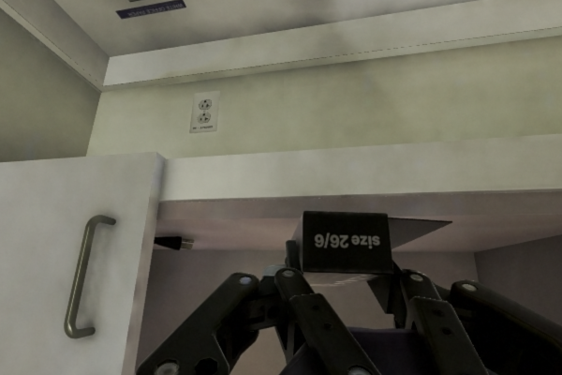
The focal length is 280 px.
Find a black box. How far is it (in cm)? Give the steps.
Position in the image: (342, 240)
Opposite edges: (370, 280), (372, 212)
Span in pixels = sqrt((372 - 370)^2 + (280 - 212)^2) = 68 px
Real span: about 3.4 cm
Depth = focal length * real span / span in pixels = 280 * 3.4 / 68 = 14.0 cm
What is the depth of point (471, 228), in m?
0.282
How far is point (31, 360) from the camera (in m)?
0.258
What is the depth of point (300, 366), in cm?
7.6
